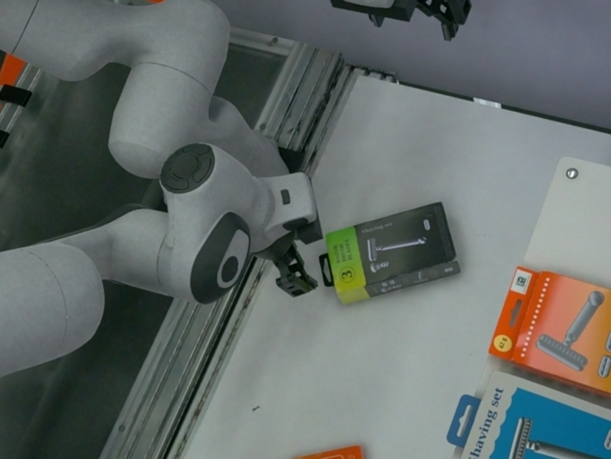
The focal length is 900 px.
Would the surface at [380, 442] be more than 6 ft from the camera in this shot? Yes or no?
no
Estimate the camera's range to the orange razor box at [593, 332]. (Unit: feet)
2.9
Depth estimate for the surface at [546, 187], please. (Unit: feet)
4.4
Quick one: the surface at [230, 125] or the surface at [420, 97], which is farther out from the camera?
surface at [420, 97]
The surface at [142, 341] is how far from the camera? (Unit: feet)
4.7
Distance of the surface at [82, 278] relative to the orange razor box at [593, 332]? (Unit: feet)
1.6
